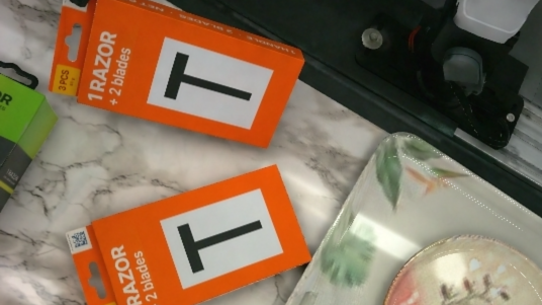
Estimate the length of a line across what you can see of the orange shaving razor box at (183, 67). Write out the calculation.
Actual span ~ 19.9 cm
Endpoints: (57, 36), (290, 94)
Apparent span = sqrt((290 - 57)**2 + (94 - 36)**2) = 240 px
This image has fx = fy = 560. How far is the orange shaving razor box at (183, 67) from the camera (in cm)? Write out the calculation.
Distance from the camera = focal length * actual span / apparent span = 560 * 19.9 / 240 = 46.4 cm
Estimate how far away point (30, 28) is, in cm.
53.8
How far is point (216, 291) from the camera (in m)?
0.503
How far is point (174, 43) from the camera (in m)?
0.467
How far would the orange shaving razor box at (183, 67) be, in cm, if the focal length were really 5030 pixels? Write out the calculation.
Distance from the camera = focal length * actual span / apparent span = 5030 * 19.9 / 240 = 417.1 cm
